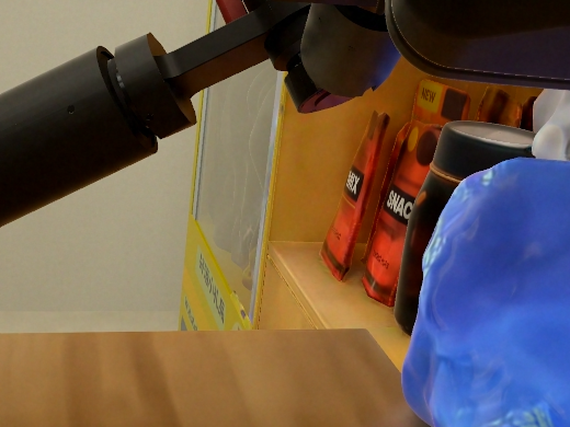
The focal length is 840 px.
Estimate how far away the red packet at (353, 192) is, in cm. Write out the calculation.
Physical span: about 18.8 cm
Edges: (331, 273), (376, 111)
Span in the image = sqrt((376 - 331)^2 + (273 - 111)^2) = 168 px
Distance = focal length * physical span / span in the image = 840 * 18.8 / 168 = 94.0 cm
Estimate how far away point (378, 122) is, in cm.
92.2
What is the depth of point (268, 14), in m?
0.398
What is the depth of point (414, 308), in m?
0.787
